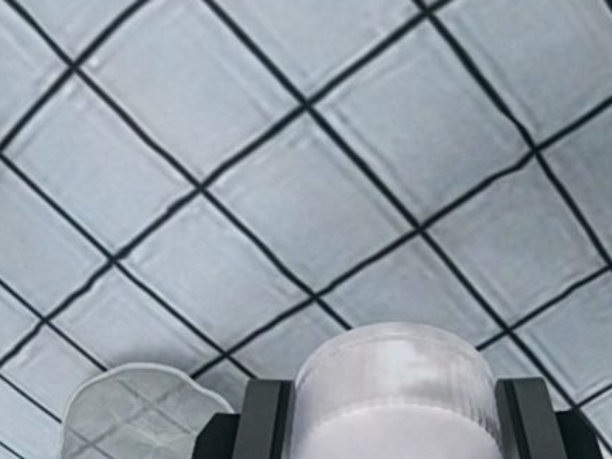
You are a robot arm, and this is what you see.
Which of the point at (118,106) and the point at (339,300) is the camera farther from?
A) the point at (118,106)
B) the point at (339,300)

B

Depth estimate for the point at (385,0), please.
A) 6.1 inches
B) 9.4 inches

A

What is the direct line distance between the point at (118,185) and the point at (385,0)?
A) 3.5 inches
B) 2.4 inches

A

